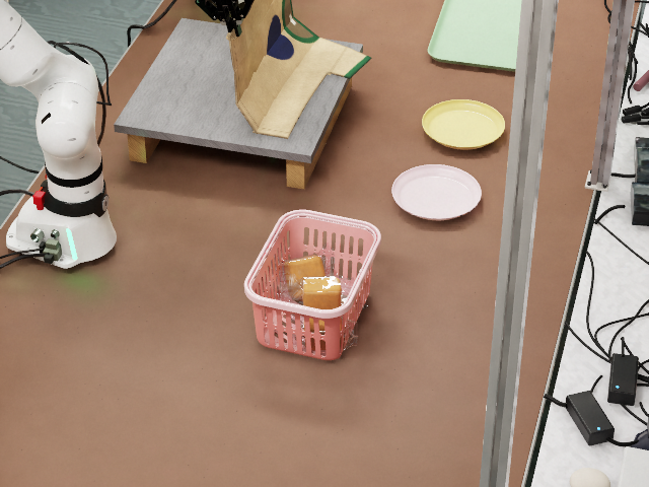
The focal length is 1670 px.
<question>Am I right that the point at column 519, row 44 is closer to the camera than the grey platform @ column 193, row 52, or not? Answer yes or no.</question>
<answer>yes</answer>
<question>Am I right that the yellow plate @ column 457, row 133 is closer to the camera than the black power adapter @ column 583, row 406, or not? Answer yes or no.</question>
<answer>no</answer>
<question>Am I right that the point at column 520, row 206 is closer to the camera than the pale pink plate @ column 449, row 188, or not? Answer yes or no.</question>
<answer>yes</answer>
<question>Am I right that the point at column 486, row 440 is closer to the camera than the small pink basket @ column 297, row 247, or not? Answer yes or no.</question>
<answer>yes</answer>
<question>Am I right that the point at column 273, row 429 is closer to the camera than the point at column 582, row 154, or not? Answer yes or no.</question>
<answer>yes</answer>
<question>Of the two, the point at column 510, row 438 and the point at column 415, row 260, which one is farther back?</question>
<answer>the point at column 415, row 260</answer>
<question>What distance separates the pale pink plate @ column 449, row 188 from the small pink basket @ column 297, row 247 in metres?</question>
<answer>0.44 m</answer>
